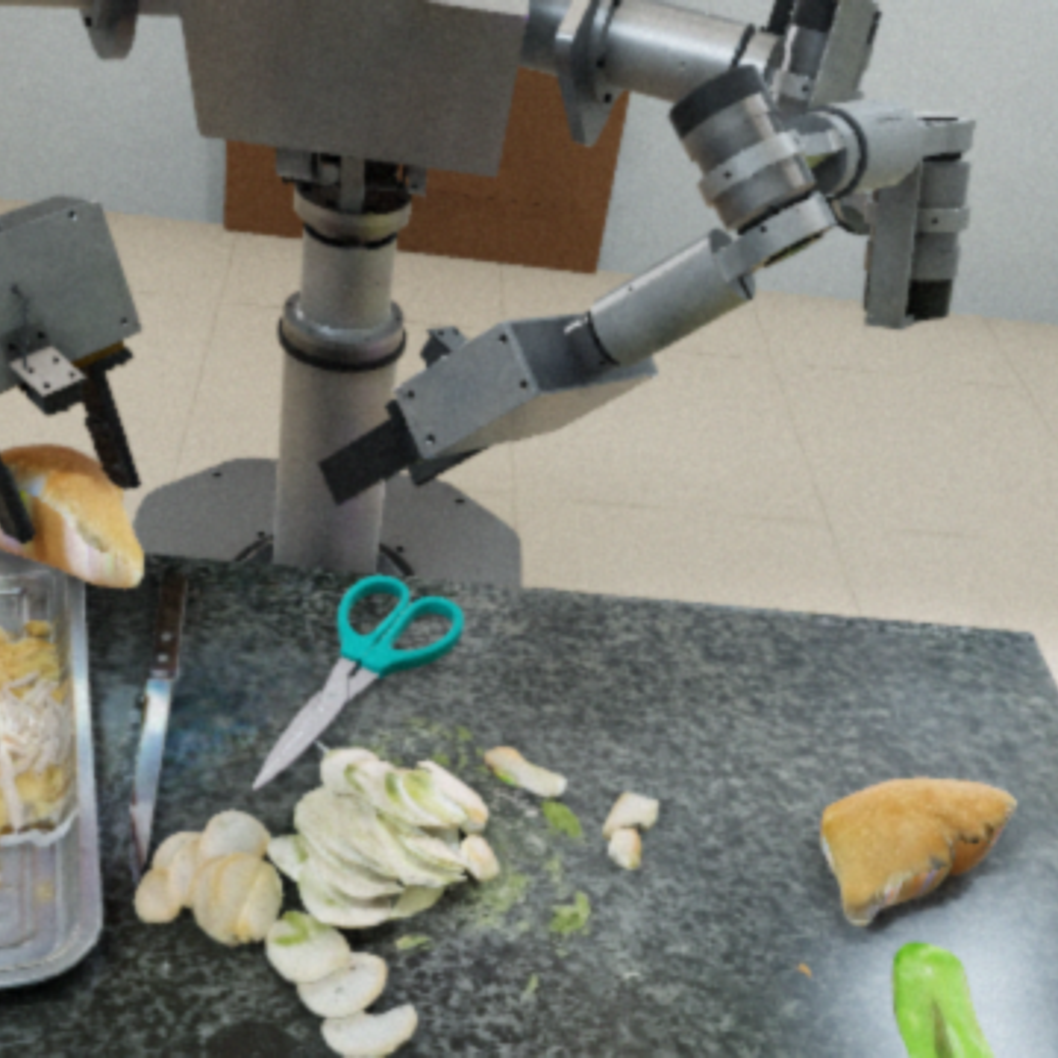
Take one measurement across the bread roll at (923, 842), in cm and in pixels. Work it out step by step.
Physical size ≈ 7.1 cm
Opposite edges: (891, 781), (943, 881)
Apparent size = sqrt((943 - 891)^2 + (881 - 781)^2) = 113 px
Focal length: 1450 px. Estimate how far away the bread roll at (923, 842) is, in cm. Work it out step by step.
Distance from the camera = focal length * physical size / apparent size = 1450 * 7.1 / 113 = 91.1 cm
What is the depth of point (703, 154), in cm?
73.0
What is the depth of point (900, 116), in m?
0.859
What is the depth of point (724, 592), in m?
2.517
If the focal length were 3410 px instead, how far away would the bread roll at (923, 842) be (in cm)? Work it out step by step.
Distance from the camera = focal length * physical size / apparent size = 3410 * 7.1 / 113 = 214.3 cm
